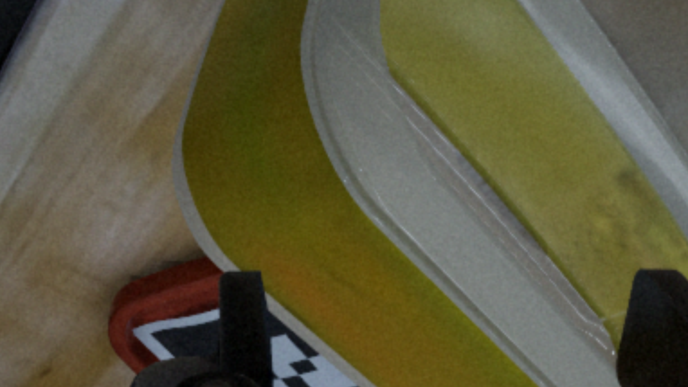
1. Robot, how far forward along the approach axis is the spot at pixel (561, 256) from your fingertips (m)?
Close to 0.169 m.
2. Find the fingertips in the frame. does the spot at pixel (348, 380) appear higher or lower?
In the frame, the spot at pixel (348, 380) appears lower than the fingertips.
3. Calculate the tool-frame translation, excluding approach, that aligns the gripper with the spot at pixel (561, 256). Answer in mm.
Go 79 mm to the right and 61 mm down.
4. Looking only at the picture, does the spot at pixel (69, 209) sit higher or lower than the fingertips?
In the picture, the spot at pixel (69, 209) appears higher than the fingertips.
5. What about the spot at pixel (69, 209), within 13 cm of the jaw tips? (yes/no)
No.
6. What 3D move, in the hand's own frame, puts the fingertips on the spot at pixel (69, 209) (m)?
In the end effector's own frame, reaching the spot at pixel (69, 209) takes a move of 0.100 m to the left, 0.052 m down and 0.197 m forward.
